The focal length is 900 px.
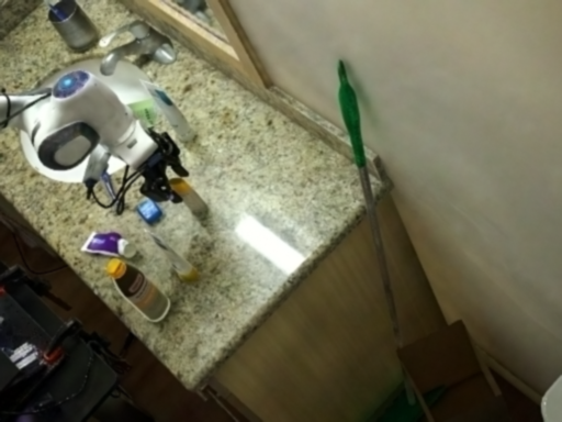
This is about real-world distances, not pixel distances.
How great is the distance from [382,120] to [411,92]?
195mm

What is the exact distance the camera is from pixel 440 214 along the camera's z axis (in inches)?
67.18

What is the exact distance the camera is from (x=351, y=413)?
229.3 centimetres

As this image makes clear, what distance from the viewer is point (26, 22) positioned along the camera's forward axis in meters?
2.402

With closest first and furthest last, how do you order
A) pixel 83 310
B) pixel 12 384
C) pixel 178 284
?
pixel 178 284
pixel 12 384
pixel 83 310

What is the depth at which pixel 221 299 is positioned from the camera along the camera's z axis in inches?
69.25

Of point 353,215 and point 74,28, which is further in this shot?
point 74,28

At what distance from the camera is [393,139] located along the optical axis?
1.576 metres

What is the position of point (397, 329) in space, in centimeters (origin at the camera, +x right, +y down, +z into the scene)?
(27.1, 27.3, 208.0)

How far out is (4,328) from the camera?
2.035 meters

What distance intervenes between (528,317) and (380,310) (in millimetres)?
409

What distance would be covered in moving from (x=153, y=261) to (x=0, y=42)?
0.909 metres

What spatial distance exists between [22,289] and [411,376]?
3.199ft

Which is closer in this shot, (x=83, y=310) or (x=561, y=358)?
(x=561, y=358)

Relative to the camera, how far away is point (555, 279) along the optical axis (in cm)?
149.9

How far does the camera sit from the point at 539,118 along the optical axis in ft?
3.616

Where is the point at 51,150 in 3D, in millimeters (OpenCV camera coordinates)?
(-403, -107, 1576)
